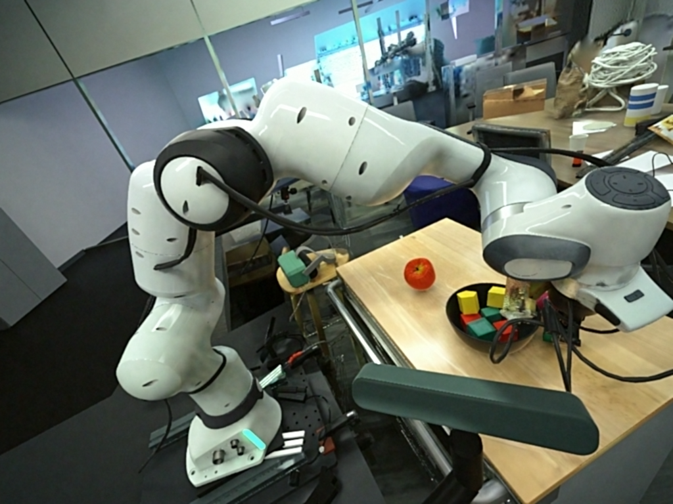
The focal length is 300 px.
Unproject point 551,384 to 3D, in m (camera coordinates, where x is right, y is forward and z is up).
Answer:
(0.370, 0.510, -0.230)

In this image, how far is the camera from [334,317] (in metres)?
2.08

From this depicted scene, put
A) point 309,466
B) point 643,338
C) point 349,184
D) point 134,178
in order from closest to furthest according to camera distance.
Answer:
point 349,184 → point 134,178 → point 643,338 → point 309,466

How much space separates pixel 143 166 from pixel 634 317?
0.63m

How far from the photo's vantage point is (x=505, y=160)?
41.4 cm

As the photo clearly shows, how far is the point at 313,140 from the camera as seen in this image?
0.31 metres

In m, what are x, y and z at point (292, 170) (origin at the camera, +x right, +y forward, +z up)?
(-0.050, 0.336, 0.093)

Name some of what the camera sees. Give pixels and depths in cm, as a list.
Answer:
- striped cylindrical container (639, 107): 167.2 cm
- headset (300, 271): 105.7 cm
- red apple (415, 270): 75.2 cm

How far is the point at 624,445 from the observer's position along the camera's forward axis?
1.616ft

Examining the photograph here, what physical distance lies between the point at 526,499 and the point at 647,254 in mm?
349

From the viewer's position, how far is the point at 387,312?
0.76m

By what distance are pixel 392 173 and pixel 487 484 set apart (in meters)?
0.48

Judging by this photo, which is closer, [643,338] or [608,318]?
[608,318]

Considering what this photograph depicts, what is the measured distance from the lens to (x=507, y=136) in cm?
149.8

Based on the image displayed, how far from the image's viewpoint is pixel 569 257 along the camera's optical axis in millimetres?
334

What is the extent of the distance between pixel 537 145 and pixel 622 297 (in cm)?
127.5

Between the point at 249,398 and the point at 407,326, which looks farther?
the point at 407,326

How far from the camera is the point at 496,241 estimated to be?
36.8cm
